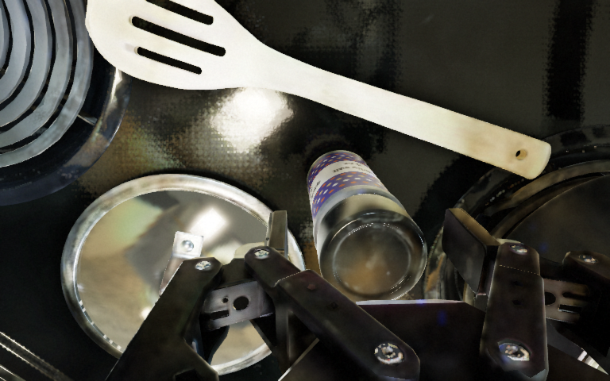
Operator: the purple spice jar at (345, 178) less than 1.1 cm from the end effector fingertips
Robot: no
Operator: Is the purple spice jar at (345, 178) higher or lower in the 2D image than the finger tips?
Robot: higher
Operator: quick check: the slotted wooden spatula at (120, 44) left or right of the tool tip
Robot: left
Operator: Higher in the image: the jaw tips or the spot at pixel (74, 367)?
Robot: the jaw tips
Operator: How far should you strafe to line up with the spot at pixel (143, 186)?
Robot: 13.4 cm left
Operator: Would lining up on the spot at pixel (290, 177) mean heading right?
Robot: no
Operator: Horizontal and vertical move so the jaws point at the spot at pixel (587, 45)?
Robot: 15.5 cm right; 8.5 cm up
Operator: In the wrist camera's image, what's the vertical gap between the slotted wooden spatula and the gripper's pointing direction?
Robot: 8.5 cm up
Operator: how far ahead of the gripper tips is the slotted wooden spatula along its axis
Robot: 6.5 cm
